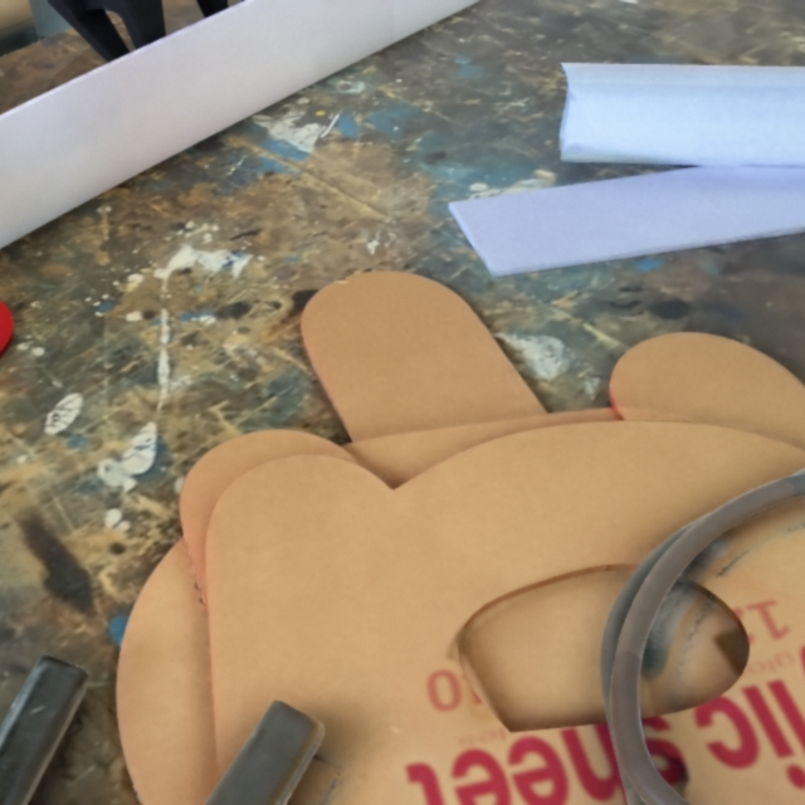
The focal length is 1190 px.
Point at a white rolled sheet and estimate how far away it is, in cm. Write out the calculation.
Position in the image: (652, 99)
Opposite edges: (714, 165), (716, 65)
Apparent size = √((716 − 714)² + (165 − 65)²) = 100 px
Real size ≈ 4.1 cm
Depth = focal length × real size ÷ apparent size = 1190 × 4.1 ÷ 100 = 48.8 cm
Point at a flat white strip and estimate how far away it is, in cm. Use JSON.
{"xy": [593, 223], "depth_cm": 48.7}
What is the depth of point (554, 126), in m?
0.555
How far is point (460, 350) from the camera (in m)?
0.434
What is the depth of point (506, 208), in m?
0.501
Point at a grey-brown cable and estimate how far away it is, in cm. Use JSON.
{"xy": [627, 699], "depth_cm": 28.3}
